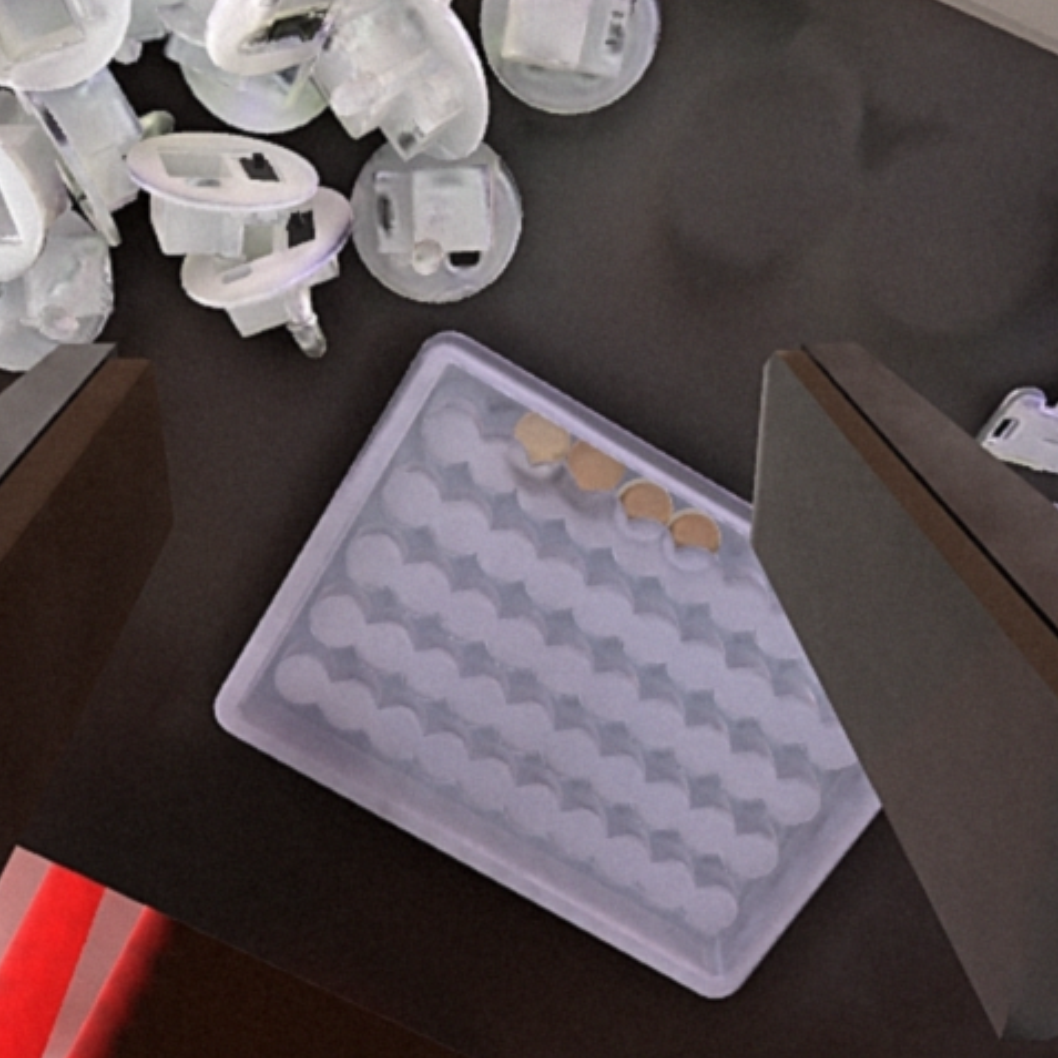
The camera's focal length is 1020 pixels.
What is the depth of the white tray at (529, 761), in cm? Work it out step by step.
Real span ≈ 12.8 cm
Edge pixels: (322, 519), (860, 834)
Span in the image = √((860 - 322)² + (834 - 519)²) = 623 px
Distance from the camera = focal length · real span / span in the image = 1020 · 12.8 / 623 = 21.0 cm
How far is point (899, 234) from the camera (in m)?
0.20
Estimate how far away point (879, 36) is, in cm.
18.9
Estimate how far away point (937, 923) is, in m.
0.23
